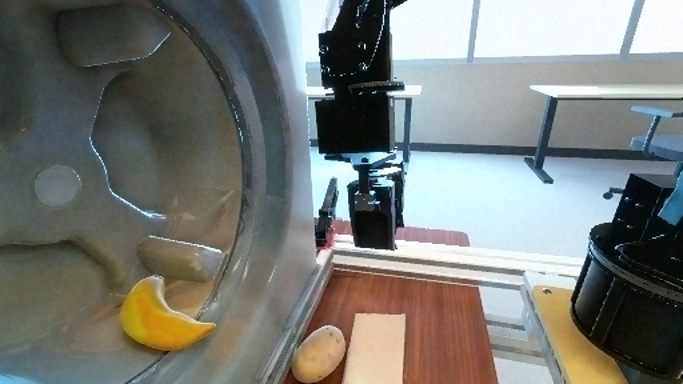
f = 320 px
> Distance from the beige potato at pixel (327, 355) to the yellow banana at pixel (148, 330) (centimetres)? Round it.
~16 cm.
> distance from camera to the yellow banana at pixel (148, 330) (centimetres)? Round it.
~21 cm.
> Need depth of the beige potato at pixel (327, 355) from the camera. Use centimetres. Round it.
~30 cm.
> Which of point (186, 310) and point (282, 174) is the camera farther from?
Point (282, 174).
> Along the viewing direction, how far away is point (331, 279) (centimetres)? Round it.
~45 cm.
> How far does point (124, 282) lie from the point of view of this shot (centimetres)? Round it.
~27 cm.
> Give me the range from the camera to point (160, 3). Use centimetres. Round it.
~19 cm.
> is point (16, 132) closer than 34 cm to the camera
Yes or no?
Yes.
